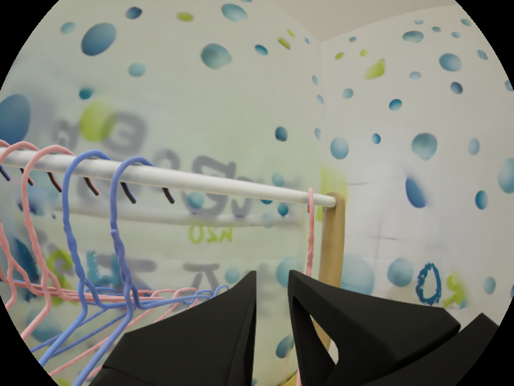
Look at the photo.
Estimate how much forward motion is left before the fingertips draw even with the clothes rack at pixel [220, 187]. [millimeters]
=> 45
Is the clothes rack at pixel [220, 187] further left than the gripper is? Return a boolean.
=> true
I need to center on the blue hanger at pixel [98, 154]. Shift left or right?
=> left
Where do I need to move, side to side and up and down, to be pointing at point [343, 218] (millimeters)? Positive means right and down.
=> 89, 0
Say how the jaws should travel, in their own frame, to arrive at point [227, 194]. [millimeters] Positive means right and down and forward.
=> -29, -37, 50
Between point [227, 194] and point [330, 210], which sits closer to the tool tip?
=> point [227, 194]
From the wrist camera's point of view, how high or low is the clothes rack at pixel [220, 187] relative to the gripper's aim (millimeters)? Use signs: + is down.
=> -42
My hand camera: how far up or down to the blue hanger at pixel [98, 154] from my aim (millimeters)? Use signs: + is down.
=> -68
